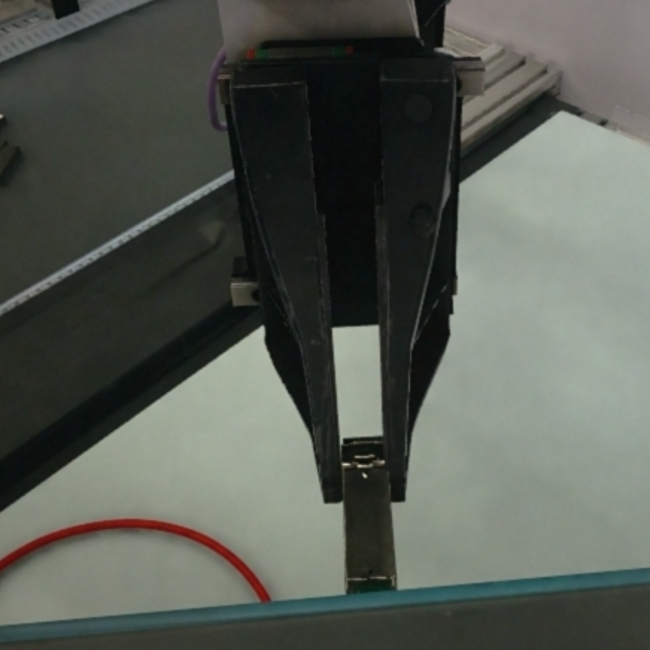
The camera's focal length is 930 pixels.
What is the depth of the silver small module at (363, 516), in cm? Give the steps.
True span ≈ 1.3 cm
Opposite edges: (343, 518), (391, 514)
Apparent span = √((391 − 343)² + (518 − 514)²) = 48 px
Distance = focal length × true span ÷ apparent span = 930 × 1.3 ÷ 48 = 25.2 cm
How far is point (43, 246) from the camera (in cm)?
77.2
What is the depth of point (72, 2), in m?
1.00
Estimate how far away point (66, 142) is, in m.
0.89
